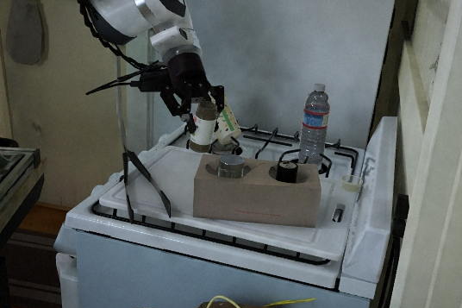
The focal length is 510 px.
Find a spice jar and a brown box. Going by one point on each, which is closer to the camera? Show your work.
Spice jar: pixel (204, 121), depth ≈ 101.9 cm
Brown box: pixel (247, 195), depth ≈ 86.6 cm
Compare the depths: 86.6 < 101.9
Answer: brown box
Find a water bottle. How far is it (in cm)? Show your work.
Location: (316, 143)
Opposite edges: (301, 125), (327, 128)
Apparent span = √((327 - 301)² + (128 - 125)²) = 26 px
Real span ≈ 6.3 cm
Distance = focal length × real span / apparent span = 510 × 6.3 / 26 = 123.6 cm
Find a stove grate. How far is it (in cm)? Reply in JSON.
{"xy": [273, 132], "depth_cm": 136.1}
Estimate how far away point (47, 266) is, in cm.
226.3
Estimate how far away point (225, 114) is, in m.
1.286
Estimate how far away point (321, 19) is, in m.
1.341
